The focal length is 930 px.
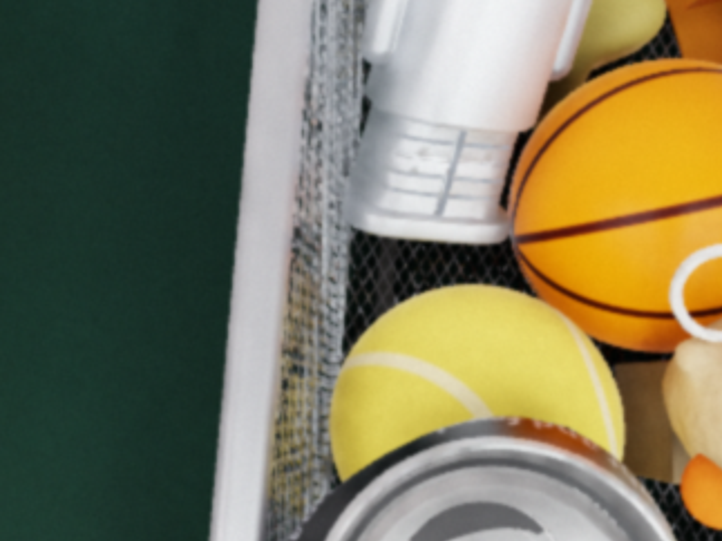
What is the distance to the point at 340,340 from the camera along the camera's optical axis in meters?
0.228

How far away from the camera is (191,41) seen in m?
0.238

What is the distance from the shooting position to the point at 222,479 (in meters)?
0.149

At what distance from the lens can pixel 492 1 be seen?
0.581 feet

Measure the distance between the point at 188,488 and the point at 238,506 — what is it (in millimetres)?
80

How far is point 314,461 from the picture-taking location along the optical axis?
200 mm

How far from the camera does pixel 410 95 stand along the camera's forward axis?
0.620 feet

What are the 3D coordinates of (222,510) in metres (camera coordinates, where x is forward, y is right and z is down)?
(0.148, -0.023, 0.039)

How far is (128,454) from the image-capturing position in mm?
223

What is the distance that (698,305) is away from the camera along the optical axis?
187 mm

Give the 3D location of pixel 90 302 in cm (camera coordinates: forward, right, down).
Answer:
(22.6, -6.8, 0.8)

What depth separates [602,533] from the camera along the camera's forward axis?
13.6 cm

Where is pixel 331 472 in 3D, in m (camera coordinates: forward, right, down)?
(0.225, -0.008, 0.049)
